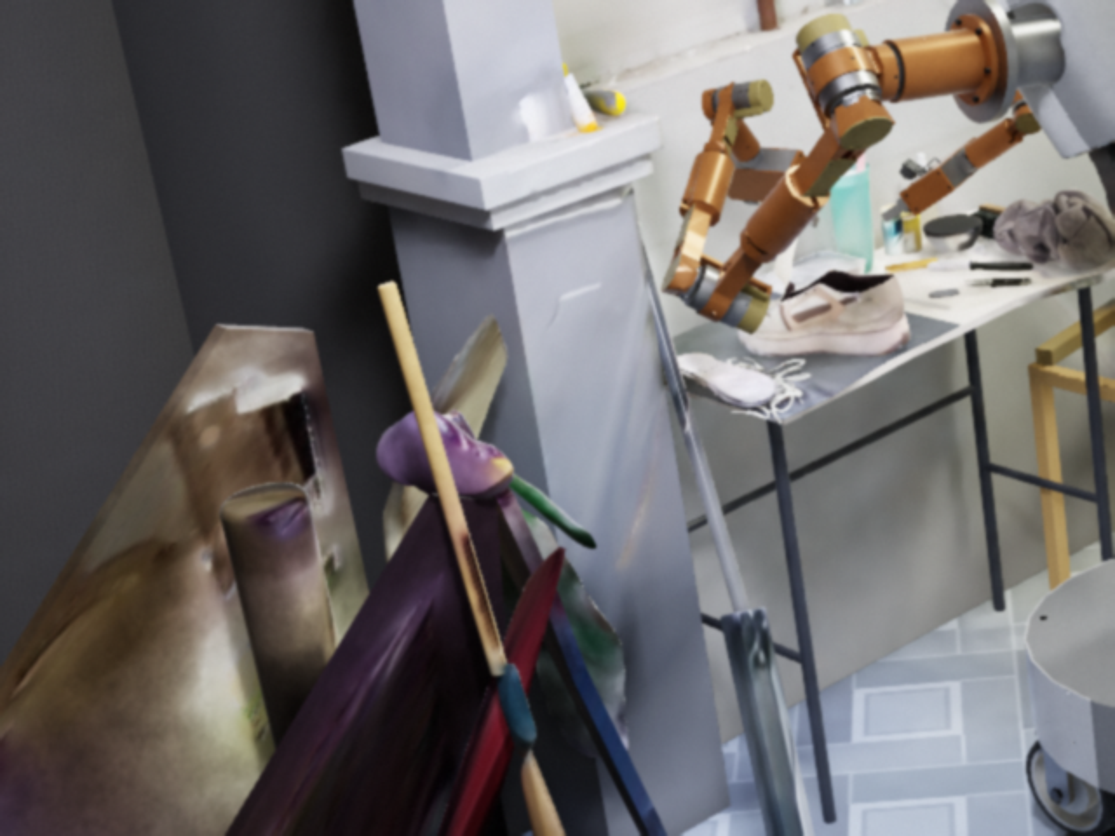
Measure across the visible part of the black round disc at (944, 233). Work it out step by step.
Real span ≈ 8.6 cm
Edge pixels: (925, 233), (978, 233)
Apparent span = 978 − 925 = 53 px
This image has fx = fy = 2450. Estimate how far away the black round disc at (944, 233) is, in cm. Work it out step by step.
Depth = focal length × real span ÷ apparent span = 2450 × 8.6 ÷ 53 = 397.5 cm
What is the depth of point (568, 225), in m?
3.514
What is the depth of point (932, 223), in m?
4.062
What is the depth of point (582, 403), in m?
3.597
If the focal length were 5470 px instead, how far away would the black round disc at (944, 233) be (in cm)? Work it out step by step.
Depth = focal length × real span ÷ apparent span = 5470 × 8.6 ÷ 53 = 887.6 cm
